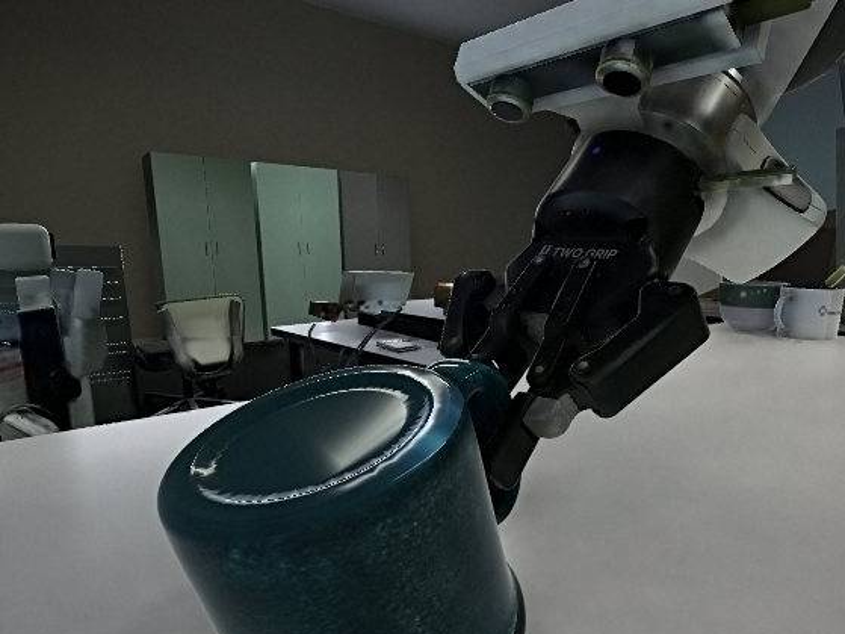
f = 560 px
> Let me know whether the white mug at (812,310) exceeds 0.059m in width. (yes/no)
Yes.
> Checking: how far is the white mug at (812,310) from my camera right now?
Approximately 0.995m.
